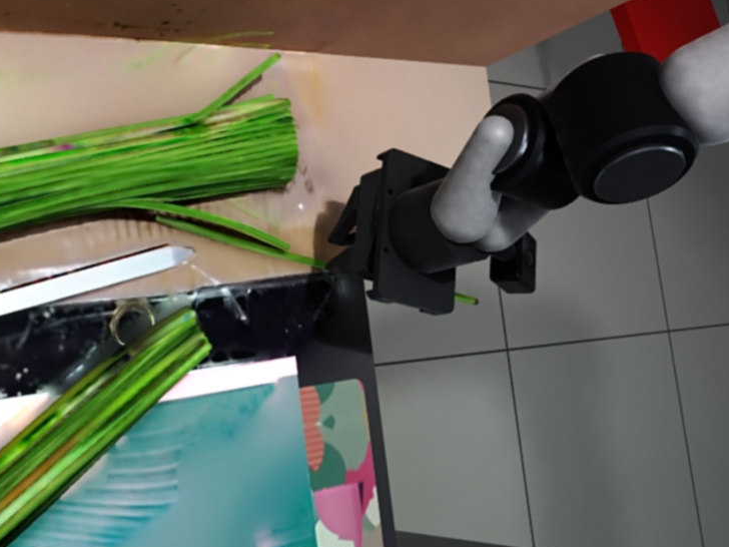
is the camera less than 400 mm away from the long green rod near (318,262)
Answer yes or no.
no
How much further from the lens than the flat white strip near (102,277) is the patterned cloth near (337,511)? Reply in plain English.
The additional distance from the camera to the patterned cloth near (337,511), beyond the flat white strip near (102,277), is 97 mm.
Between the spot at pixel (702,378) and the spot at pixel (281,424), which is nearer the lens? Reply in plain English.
Checking the spot at pixel (281,424) against the spot at pixel (702,378), the one with less depth is the spot at pixel (281,424).
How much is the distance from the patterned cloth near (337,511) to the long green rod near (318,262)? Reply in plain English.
The direct distance between the patterned cloth near (337,511) and the long green rod near (318,262) works out to 186 mm.
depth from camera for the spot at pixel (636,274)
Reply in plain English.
The spot at pixel (636,274) appears at a camera distance of 2218 mm.
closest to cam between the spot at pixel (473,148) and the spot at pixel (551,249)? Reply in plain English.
In the depth comparison of the spot at pixel (473,148) and the spot at pixel (551,249), the closer one is the spot at pixel (473,148).
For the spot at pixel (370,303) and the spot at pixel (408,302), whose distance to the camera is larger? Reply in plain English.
Of the pair the spot at pixel (370,303) and the spot at pixel (408,302), the one farther out is the spot at pixel (370,303).
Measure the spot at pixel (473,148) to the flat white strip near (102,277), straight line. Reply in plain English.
Going straight from the spot at pixel (473,148) to the flat white strip near (102,277) covers 253 mm.
